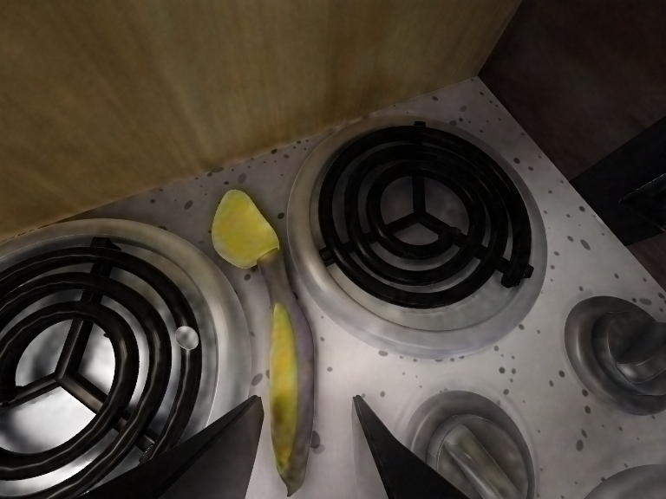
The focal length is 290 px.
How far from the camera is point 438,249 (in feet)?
0.435

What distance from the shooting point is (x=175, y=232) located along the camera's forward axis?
14.4 cm

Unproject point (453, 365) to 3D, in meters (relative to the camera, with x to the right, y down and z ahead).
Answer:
(0.055, 0.053, 0.133)

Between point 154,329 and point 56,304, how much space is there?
1.52 inches

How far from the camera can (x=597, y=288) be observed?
0.503 ft

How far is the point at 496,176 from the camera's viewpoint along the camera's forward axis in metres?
0.152

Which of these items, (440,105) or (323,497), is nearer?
(323,497)

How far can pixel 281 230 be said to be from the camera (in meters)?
0.150

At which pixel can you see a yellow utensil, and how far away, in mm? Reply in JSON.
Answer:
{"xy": [235, 241], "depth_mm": 143}

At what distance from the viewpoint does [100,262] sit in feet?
0.391

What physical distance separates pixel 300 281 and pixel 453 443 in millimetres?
89

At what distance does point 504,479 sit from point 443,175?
0.413ft

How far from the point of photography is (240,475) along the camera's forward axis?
80 millimetres

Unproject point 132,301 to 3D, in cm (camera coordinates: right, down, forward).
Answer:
(-7.8, 2.0, 11.3)

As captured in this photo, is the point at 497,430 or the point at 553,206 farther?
the point at 553,206

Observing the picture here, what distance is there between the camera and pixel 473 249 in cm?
13.4

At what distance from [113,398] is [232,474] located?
58 mm

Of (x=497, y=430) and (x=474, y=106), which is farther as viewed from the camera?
(x=474, y=106)
